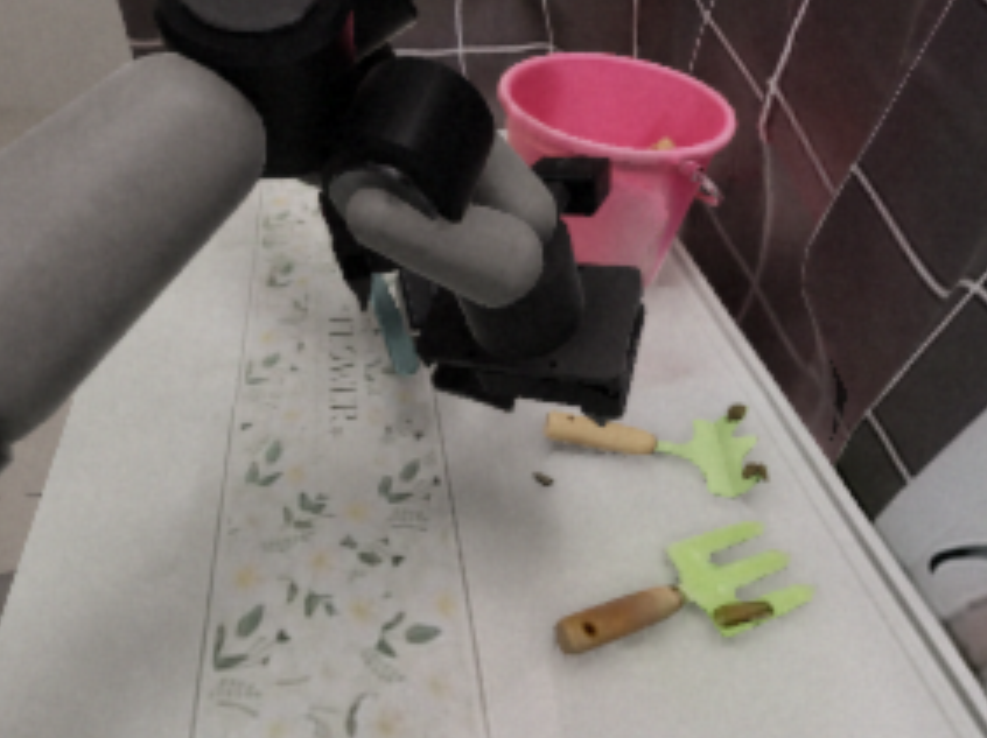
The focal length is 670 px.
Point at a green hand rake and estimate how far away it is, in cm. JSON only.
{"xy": [719, 456], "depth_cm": 50.8}
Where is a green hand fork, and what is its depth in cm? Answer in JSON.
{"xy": [617, 620], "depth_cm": 38.6}
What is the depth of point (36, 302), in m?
0.168
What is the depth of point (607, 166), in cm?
36.2
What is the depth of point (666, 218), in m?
0.580
